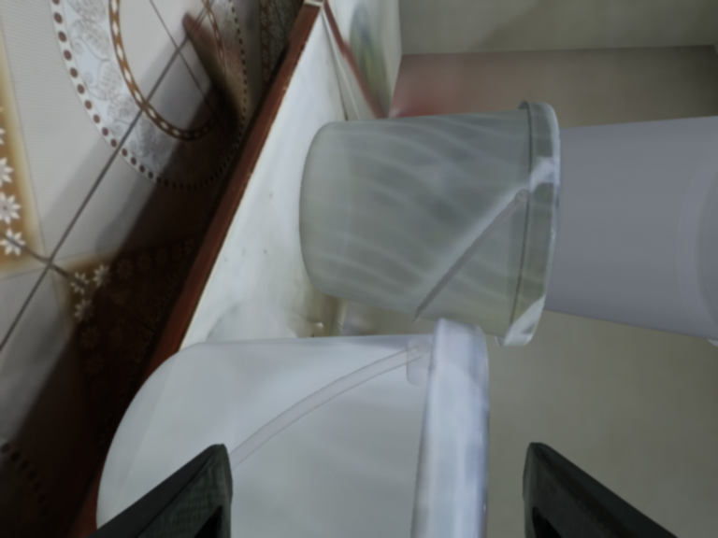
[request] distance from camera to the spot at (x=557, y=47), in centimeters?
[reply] I'd say 85.5 centimeters.
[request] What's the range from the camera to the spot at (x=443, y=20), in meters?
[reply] Somewhere near 0.850 meters.
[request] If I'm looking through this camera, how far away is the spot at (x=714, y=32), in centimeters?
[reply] About 78.1 centimeters.
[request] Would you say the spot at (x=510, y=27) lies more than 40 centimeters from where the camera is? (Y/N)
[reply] Y
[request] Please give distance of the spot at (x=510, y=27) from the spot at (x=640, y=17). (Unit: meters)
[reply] Around 0.227 meters.
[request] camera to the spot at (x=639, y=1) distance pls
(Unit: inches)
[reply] Looks like 29.9 inches.
